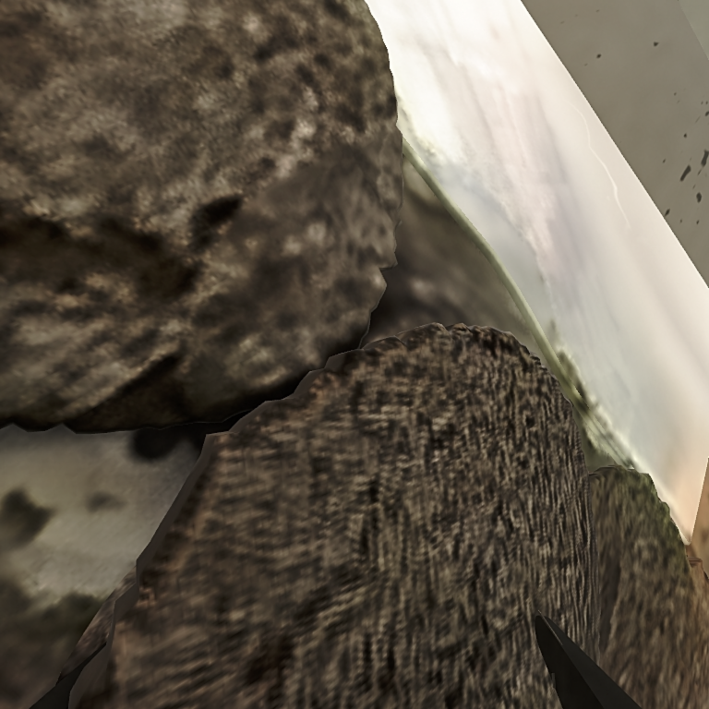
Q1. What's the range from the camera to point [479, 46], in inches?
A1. 11.6

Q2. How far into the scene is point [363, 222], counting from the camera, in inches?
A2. 6.0

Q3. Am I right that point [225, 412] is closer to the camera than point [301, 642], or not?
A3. no

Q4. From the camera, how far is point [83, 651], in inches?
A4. 5.3

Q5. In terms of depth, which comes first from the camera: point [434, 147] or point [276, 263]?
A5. point [276, 263]

